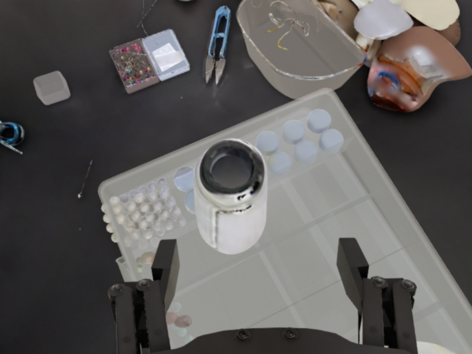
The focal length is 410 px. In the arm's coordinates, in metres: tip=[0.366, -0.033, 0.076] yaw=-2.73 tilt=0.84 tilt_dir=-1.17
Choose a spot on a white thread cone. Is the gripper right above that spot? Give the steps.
White thread cone: at (232, 217)
Where the gripper would land: (247, 281)
Offset right in the picture ≈ -0.012 m
Offset up in the picture ≈ 0.026 m
Picture right, in the arm's axes = (cos(yaw), sin(yaw)) = (cos(-2.73), sin(-2.73)) = (-0.916, -0.400)
Picture up, in the arm's axes = (-sin(yaw), cos(yaw)) = (0.400, -0.916)
Move = offset right × picture right + offset up × picture up = -0.012 × (-0.916, -0.400) + 0.026 × (0.400, -0.916) = (0.021, -0.019) m
Target = tip + move = (0.366, -0.033) + (0.021, -0.019) = (0.387, -0.052) m
Distance to move = √(0.021² + (-0.019)²) = 0.028 m
Lined up (within 0.02 m)? 0.028 ≥ 0.02, so no
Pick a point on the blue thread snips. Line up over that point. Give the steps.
Blue thread snips: at (225, 9)
Where the gripper would land: (247, 281)
Offset right in the picture ≈ -0.018 m
Offset up in the picture ≈ 0.318 m
Picture right, in the arm's axes = (cos(yaw), sin(yaw)) = (cos(-2.73), sin(-2.73)) = (-0.916, -0.400)
Picture up, in the arm's axes = (-sin(yaw), cos(yaw)) = (0.400, -0.916)
Move = offset right × picture right + offset up × picture up = -0.018 × (-0.916, -0.400) + 0.318 × (0.400, -0.916) = (0.144, -0.284) m
Target = tip + move = (0.366, -0.033) + (0.144, -0.284) = (0.510, -0.317) m
Distance to move = √(0.144² + (-0.284)²) = 0.318 m
Already lined up (within 0.02 m)? 0.318 ≥ 0.02, so no
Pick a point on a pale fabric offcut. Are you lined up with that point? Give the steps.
Pale fabric offcut: at (390, 23)
Where the gripper would land: (247, 281)
Offset right in the picture ≈ 0.145 m
Offset up in the picture ≈ 0.251 m
Picture right, in the arm's axes = (cos(yaw), sin(yaw)) = (cos(-2.73), sin(-2.73)) = (-0.916, -0.400)
Picture up, in the arm's axes = (-sin(yaw), cos(yaw)) = (0.400, -0.916)
Move = offset right × picture right + offset up × picture up = 0.145 × (-0.916, -0.400) + 0.251 × (0.400, -0.916) = (-0.032, -0.288) m
Target = tip + move = (0.366, -0.033) + (-0.032, -0.288) = (0.334, -0.321) m
Distance to move = √((-0.032)² + (-0.288)²) = 0.290 m
Lined up (within 0.02 m)? 0.290 ≥ 0.02, so no
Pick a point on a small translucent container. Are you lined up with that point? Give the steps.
Small translucent container: at (46, 84)
Where the gripper would land: (247, 281)
Offset right in the picture ≈ -0.217 m
Offset up in the picture ≈ 0.221 m
Picture right, in the arm's axes = (cos(yaw), sin(yaw)) = (cos(-2.73), sin(-2.73)) = (-0.916, -0.400)
Picture up, in the arm's axes = (-sin(yaw), cos(yaw)) = (0.400, -0.916)
Move = offset right × picture right + offset up × picture up = -0.217 × (-0.916, -0.400) + 0.221 × (0.400, -0.916) = (0.287, -0.116) m
Target = tip + move = (0.366, -0.033) + (0.287, -0.116) = (0.653, -0.149) m
Distance to move = √(0.287² + (-0.116)²) = 0.310 m
Lined up (within 0.02 m)? 0.310 ≥ 0.02, so no
